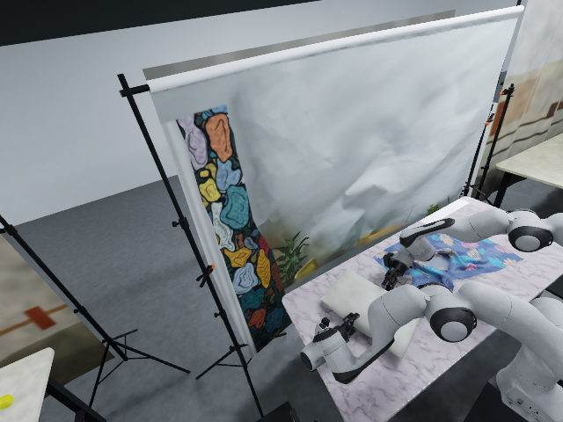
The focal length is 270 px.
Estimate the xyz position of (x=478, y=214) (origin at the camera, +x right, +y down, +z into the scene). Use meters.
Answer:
(0.815, 0.013, 1.115)

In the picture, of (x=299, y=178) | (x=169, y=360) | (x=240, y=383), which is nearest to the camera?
(x=299, y=178)

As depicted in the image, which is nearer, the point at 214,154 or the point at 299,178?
the point at 214,154

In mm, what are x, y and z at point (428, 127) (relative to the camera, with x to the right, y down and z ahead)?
(863, -487, 1583)

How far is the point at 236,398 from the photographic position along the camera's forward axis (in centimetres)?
176.5

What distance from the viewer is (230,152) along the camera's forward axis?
111.5 cm

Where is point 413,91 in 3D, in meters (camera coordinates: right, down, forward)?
(0.709, -0.638, 1.447)

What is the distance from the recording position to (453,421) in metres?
1.51

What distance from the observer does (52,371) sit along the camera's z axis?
162.6 cm

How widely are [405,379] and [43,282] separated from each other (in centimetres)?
176.7

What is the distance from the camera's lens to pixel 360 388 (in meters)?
1.06

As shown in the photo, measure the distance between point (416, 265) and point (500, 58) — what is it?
4.020 feet

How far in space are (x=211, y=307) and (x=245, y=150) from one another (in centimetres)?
172.7

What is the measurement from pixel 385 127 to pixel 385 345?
44.96 inches

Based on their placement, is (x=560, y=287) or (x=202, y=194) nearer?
(x=202, y=194)

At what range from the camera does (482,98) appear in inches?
62.46

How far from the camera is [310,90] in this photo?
48.82 inches

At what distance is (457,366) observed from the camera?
1739 millimetres

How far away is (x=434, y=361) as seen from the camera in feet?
3.62

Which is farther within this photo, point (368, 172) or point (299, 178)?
point (368, 172)

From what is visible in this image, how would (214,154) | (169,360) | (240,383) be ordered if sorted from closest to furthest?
(214,154)
(240,383)
(169,360)

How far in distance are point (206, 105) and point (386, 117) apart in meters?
1.00

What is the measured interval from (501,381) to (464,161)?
131.8 cm
